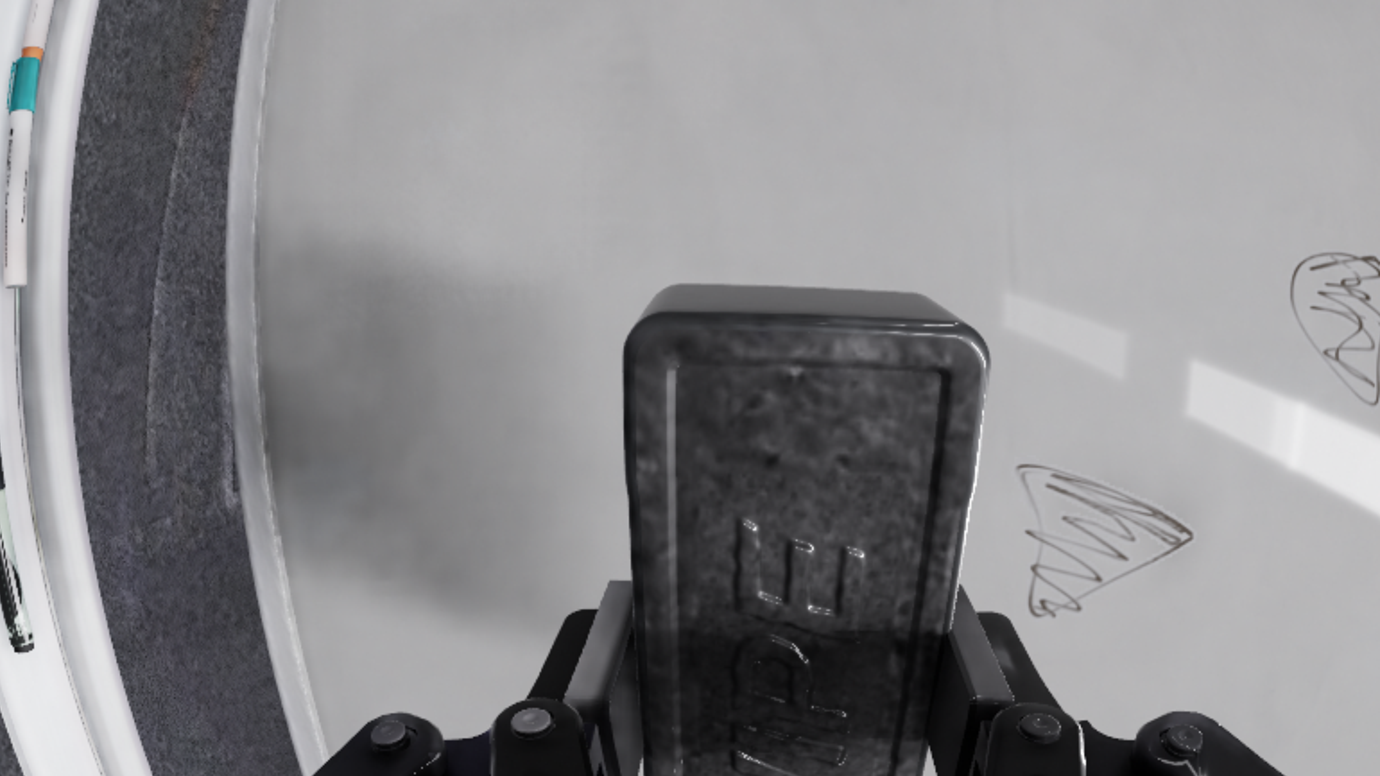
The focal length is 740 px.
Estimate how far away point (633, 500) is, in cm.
10.0
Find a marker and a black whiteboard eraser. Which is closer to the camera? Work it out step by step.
Marker: at (18, 628), depth ~ 24.8 cm
Black whiteboard eraser: at (816, 748), depth ~ 11.3 cm
Compare the depths: 11.3 < 24.8
Closer: black whiteboard eraser
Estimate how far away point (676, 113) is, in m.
0.251
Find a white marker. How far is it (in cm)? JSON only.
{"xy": [15, 205], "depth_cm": 25.6}
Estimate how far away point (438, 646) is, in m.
0.269
